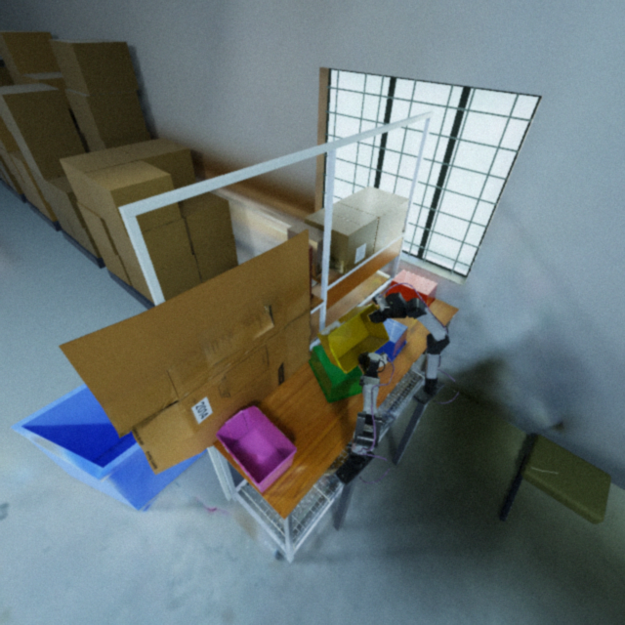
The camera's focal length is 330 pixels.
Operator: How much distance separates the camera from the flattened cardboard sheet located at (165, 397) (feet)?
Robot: about 4.1 ft
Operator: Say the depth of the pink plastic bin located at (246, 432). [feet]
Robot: about 5.4 ft
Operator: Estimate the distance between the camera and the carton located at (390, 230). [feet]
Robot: about 7.0 ft
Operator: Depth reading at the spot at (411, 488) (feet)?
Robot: about 7.7 ft
